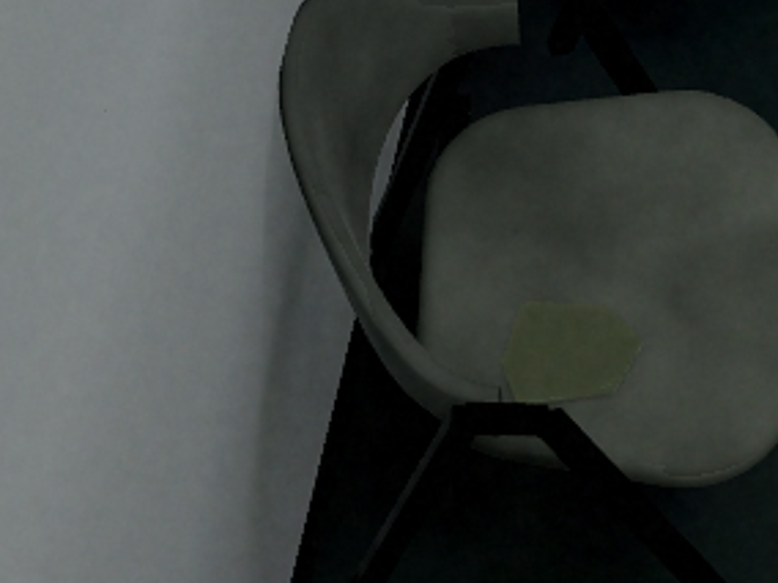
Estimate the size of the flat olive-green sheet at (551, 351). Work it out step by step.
Actual size ≈ 12.8 cm
Opposite edges: (504, 351), (637, 351)
Size in pixels = 637 − 504 = 133 px
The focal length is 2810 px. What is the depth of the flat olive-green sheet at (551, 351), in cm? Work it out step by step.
Depth = focal length × actual size / size in pixels = 2810 × 12.8 / 133 = 270.4 cm
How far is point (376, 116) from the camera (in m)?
2.747
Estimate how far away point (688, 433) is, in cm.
270.9
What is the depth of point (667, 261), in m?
2.800
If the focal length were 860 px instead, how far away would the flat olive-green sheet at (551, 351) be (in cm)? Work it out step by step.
Depth = focal length × actual size / size in pixels = 860 × 12.8 / 133 = 82.8 cm
